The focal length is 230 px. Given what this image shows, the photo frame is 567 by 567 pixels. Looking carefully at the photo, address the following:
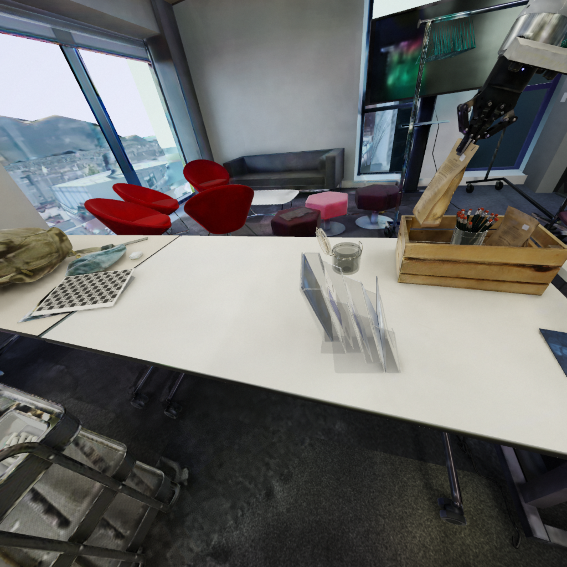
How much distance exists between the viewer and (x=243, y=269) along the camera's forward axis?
911 millimetres

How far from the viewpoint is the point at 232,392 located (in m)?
1.272

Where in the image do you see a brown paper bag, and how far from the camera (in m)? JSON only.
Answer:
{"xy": [434, 194], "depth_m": 0.605}

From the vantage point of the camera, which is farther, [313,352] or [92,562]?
[92,562]

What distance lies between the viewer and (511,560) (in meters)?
0.715

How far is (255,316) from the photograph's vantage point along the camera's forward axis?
0.686 m

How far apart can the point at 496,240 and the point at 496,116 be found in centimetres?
32.6

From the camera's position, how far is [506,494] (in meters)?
0.830

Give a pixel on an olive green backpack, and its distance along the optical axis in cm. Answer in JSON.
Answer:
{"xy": [47, 247], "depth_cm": 101.4}

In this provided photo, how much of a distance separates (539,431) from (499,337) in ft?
0.682

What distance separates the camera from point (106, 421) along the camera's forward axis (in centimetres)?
122.9

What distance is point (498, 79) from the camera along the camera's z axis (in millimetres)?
460

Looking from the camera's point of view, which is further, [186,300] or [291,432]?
[291,432]

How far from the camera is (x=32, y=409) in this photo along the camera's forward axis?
63.5 cm

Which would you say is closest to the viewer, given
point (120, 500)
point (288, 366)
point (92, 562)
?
point (288, 366)

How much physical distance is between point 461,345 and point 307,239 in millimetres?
703

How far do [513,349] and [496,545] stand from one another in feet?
2.546

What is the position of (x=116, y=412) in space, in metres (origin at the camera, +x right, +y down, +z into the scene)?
(-0.937, 0.723, 1.262)

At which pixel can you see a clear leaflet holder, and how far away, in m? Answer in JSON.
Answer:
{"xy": [357, 351], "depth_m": 0.451}

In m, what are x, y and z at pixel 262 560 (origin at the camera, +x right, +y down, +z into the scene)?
(-0.071, 0.953, 0.776)

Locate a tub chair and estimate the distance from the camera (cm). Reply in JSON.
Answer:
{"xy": [206, 210], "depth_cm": 209.6}
